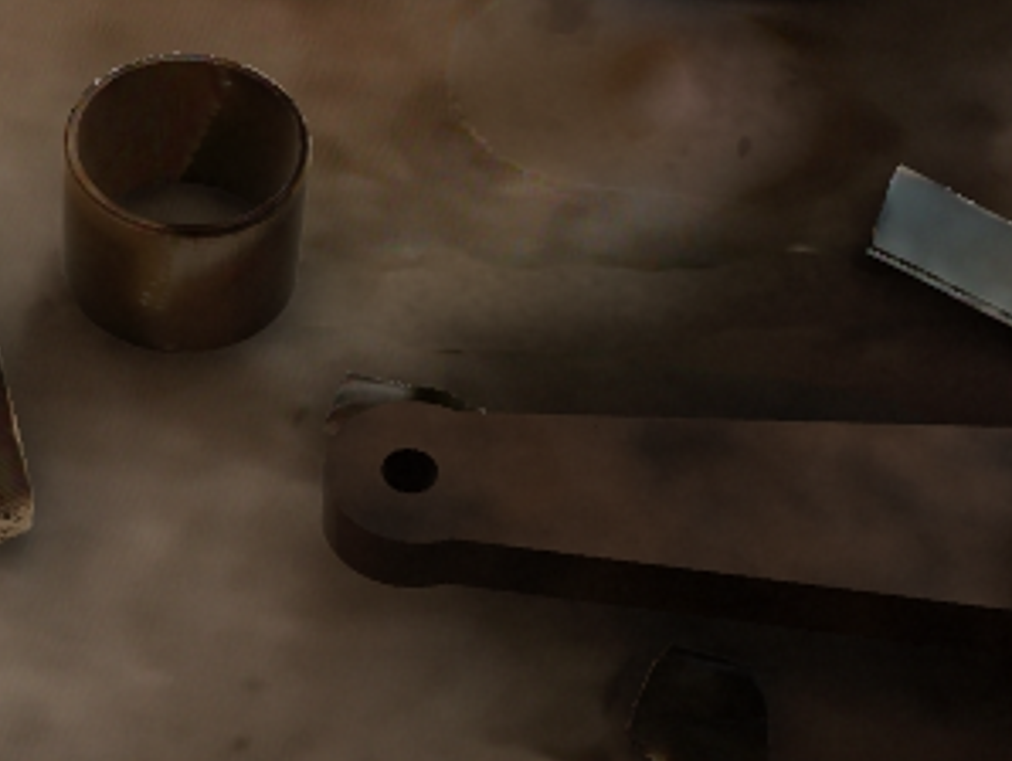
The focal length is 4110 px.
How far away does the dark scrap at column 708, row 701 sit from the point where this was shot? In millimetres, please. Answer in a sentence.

The estimated depth of the dark scrap at column 708, row 701 from the camera is 933 millimetres.

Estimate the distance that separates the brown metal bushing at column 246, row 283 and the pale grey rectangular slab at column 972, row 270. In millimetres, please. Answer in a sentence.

The distance of the brown metal bushing at column 246, row 283 from the pale grey rectangular slab at column 972, row 270 is about 183 millimetres.

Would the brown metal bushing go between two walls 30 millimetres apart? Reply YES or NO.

NO

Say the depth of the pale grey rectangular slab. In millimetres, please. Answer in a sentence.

From where the picture was taken, the pale grey rectangular slab is about 1016 millimetres away.

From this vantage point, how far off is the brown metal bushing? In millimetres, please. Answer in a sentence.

In camera coordinates, the brown metal bushing has a depth of 991 millimetres.

